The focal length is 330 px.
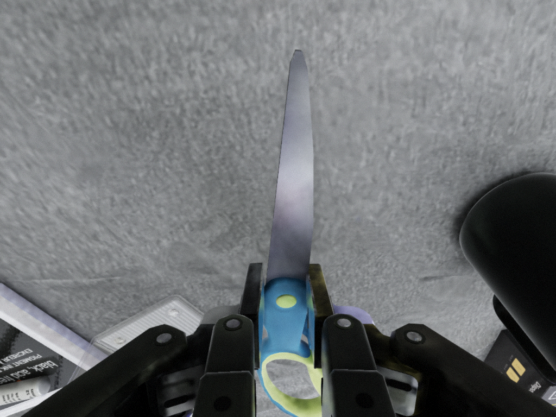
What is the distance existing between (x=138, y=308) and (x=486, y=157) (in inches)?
9.85

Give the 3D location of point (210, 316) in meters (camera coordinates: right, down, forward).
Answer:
(-0.022, 0.035, 0.108)

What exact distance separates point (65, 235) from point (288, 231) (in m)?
0.147

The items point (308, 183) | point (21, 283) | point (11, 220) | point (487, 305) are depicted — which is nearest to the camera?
point (308, 183)

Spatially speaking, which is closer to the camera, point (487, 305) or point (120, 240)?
point (120, 240)

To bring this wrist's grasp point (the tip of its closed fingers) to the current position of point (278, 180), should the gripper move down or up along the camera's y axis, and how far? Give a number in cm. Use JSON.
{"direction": "up", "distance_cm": 4.2}

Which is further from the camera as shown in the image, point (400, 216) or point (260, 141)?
point (400, 216)

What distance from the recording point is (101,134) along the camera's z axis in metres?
0.159

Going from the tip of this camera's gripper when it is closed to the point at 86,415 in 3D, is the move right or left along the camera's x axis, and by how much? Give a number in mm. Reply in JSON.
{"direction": "left", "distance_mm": 43}

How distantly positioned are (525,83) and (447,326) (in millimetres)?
225

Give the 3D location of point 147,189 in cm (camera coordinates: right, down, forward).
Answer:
(-7.2, -1.1, 18.0)

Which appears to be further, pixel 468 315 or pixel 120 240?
pixel 468 315

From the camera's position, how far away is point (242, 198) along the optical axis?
0.632ft

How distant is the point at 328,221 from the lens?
0.212 meters

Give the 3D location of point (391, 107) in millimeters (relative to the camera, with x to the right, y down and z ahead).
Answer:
(59, -53, 171)

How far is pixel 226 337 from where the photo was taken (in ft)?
0.296

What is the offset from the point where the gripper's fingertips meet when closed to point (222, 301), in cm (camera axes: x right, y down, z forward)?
(-4.4, 3.6, 10.2)

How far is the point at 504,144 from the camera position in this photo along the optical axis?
7.69 inches

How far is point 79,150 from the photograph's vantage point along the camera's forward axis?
162 mm

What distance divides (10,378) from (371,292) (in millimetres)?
272

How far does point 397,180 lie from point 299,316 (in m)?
0.106

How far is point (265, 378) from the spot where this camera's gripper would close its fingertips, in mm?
71

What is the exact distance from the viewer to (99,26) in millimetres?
133

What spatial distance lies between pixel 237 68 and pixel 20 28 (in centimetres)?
8.6

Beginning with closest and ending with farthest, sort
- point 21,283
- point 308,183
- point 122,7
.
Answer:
point 308,183
point 122,7
point 21,283

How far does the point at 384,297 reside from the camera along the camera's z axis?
26.9 centimetres

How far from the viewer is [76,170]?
0.168 m
